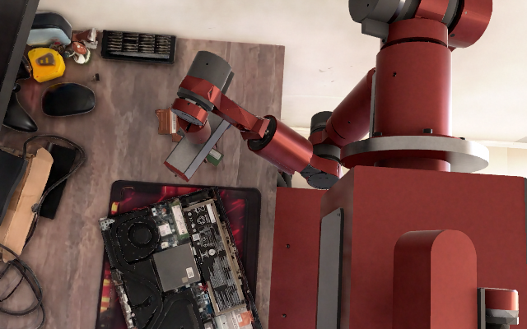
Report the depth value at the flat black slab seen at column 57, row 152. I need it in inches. About 44.3 inches
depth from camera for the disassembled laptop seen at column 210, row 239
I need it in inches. About 42.6 inches
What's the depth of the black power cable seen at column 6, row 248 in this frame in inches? About 40.9 inches
